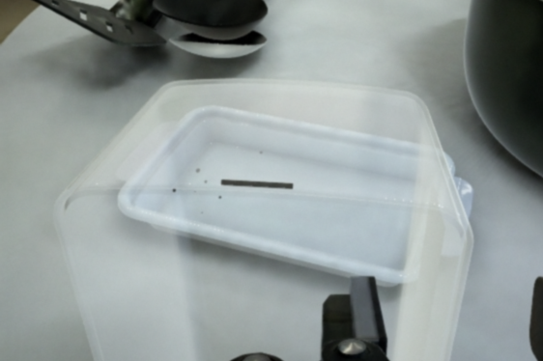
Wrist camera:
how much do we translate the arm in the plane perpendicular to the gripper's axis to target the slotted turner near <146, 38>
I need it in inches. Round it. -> 6 inches left; 3 inches up
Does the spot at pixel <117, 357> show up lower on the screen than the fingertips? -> Yes
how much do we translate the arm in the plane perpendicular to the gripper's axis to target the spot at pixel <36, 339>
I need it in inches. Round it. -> 6 inches left; 2 inches down
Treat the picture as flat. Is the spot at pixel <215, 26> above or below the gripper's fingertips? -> Above
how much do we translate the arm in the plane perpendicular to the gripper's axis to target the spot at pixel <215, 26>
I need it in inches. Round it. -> 4 inches left; 3 inches up
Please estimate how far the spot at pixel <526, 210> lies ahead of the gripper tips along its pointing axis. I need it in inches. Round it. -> About 6 inches
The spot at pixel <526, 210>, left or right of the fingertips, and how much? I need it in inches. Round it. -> 3 inches right
